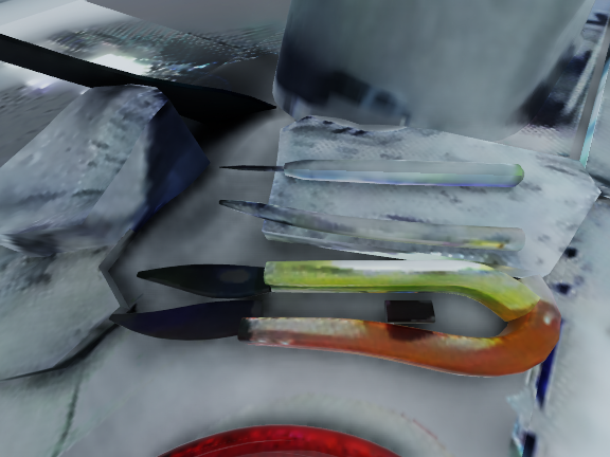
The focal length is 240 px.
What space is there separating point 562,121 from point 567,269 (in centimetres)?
7.0

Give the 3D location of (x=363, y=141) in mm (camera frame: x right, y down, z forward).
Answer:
(23, -32, 87)

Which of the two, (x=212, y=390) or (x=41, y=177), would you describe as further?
(x=41, y=177)

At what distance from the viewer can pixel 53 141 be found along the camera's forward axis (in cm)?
8.8

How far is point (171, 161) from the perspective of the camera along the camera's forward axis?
0.09m

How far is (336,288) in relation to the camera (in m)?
0.06

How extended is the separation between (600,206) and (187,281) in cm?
12.4

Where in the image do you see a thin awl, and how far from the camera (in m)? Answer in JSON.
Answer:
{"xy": [315, 168], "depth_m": 0.076}

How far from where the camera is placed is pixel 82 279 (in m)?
0.08

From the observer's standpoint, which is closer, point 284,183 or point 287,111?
point 284,183

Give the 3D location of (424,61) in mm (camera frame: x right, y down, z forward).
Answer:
(42, -57, 78)

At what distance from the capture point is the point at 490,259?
0.06 meters

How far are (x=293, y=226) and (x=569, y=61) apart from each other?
0.533 feet

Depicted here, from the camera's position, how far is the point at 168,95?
0.10m

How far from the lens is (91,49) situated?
180 millimetres

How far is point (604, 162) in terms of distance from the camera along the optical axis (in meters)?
0.07

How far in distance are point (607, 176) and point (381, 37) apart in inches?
3.36

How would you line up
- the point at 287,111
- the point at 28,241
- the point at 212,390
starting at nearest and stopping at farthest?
the point at 212,390 → the point at 28,241 → the point at 287,111
